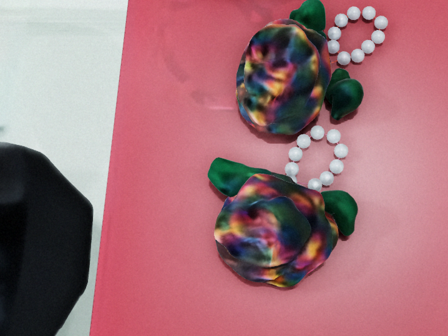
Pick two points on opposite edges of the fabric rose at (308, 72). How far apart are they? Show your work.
Actual size ≈ 6.5 cm
Endpoints: (300, 130), (319, 0)
Size in pixels = √((319 - 300)² + (130 - 0)²) = 131 px
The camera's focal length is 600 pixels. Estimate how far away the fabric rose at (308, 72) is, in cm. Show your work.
Distance from the camera = focal length · actual size / size in pixels = 600 · 6.5 / 131 = 29.8 cm
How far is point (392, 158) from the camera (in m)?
0.291
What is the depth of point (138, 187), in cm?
28.9
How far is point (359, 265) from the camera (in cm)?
27.9
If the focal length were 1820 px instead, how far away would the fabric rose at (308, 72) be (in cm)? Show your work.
Distance from the camera = focal length · actual size / size in pixels = 1820 · 6.5 / 131 = 90.3 cm
